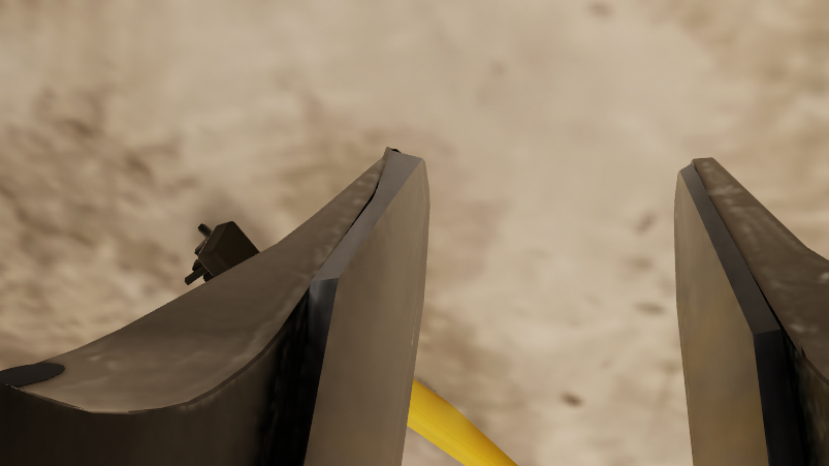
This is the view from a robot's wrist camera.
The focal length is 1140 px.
- The yellow handled brush at [457, 429] is to the right of the end effector, true?
- no
- What is the fingertip distance to the spot at pixel [238, 242]? No need to be exact.
- 0.10 m
- Test item: indicate whether the spot at pixel [441, 436] is located left or right of the gripper.
- left
